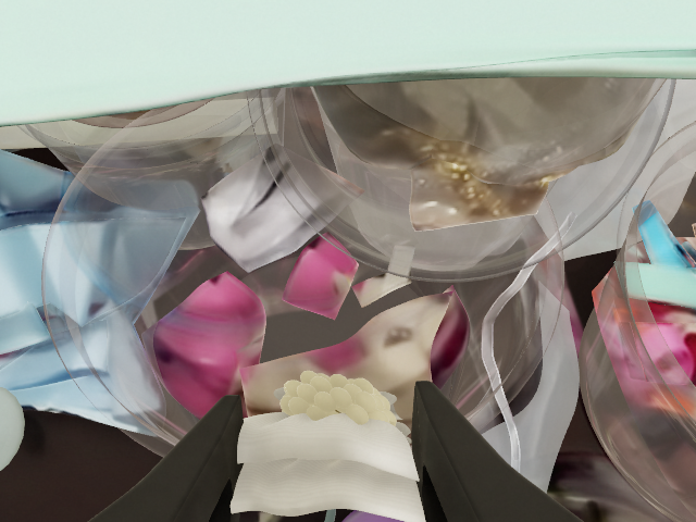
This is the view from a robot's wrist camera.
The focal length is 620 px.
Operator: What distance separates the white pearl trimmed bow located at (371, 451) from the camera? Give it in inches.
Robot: 4.2 in.
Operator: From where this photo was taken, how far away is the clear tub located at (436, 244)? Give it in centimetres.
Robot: 20.2 cm.
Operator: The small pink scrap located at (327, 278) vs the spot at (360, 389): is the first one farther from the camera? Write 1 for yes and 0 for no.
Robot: 1
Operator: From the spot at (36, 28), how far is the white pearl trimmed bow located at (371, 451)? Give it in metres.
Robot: 0.098 m.
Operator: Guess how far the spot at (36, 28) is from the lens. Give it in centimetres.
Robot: 11.6 cm.
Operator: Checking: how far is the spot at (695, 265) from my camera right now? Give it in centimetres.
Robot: 23.2 cm.
